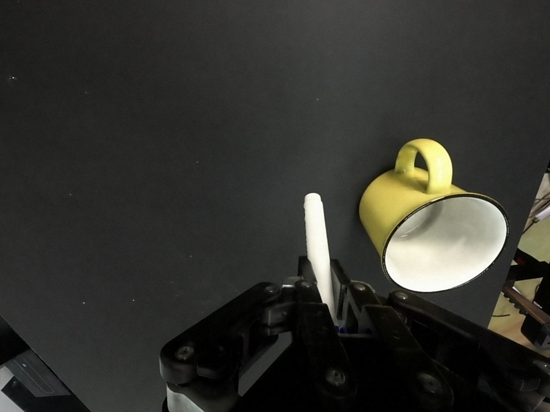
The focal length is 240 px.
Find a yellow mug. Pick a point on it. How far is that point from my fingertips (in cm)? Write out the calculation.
Where the fingertips would meet: pixel (316, 270), depth ≈ 16.8 cm
Yellow mug: pixel (412, 242), depth ≈ 26.5 cm
Forward = object depth - fingertip depth = 26.5 - 16.8 = 9.7 cm
Right of the fingertips ≈ 12.1 cm
Down from the fingertips ≈ -0.5 cm
Straight-line distance = √(forward² + right² + down²) = √(9.7² + 12.1² + (-0.5)²) = 15.5 cm
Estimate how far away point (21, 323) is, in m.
0.354
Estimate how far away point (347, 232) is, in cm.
28.8
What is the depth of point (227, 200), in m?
0.268
